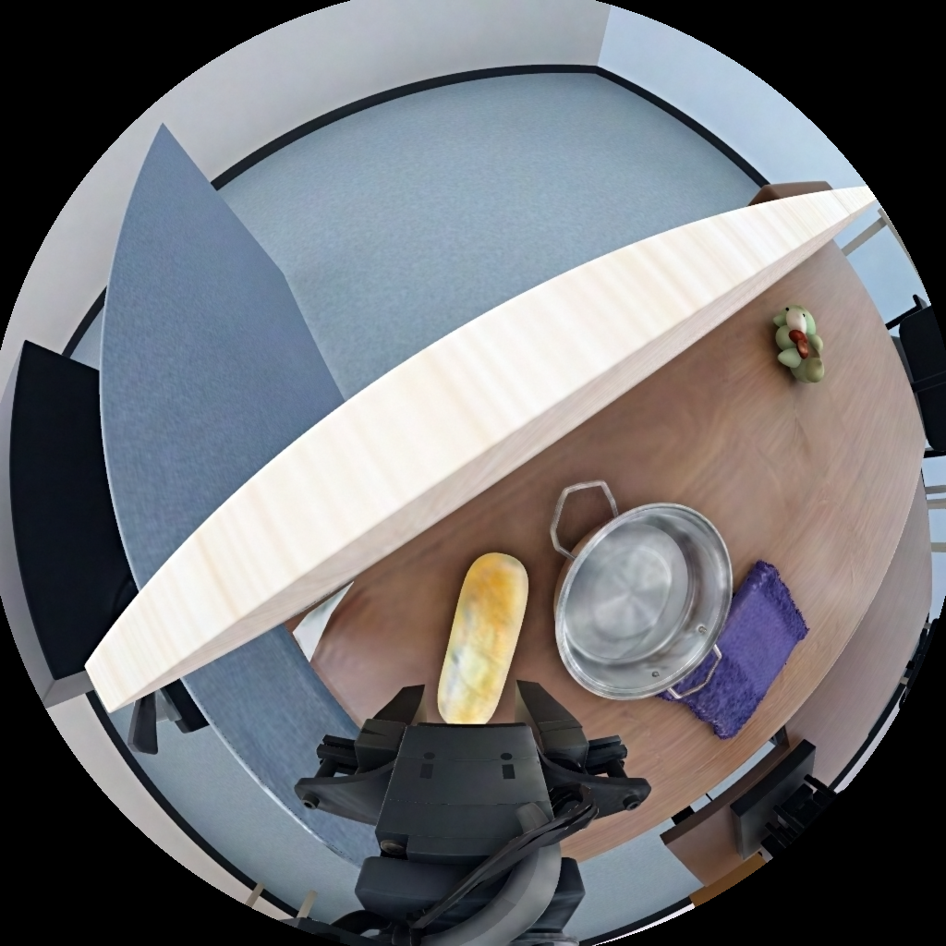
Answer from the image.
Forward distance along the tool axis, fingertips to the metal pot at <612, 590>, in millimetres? Around 46 mm to go.
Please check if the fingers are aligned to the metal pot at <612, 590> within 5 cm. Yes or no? no
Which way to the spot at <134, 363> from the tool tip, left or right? For the spot at <134, 363>, it's left.
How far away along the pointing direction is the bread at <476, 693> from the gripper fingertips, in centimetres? Looks like 2.3 cm.
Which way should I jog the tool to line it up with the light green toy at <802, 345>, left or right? Confirmed: right.
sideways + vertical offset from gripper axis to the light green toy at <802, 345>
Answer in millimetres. Go 245 mm right and 196 mm up.
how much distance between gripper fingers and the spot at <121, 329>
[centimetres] 35.5 cm, roughly.
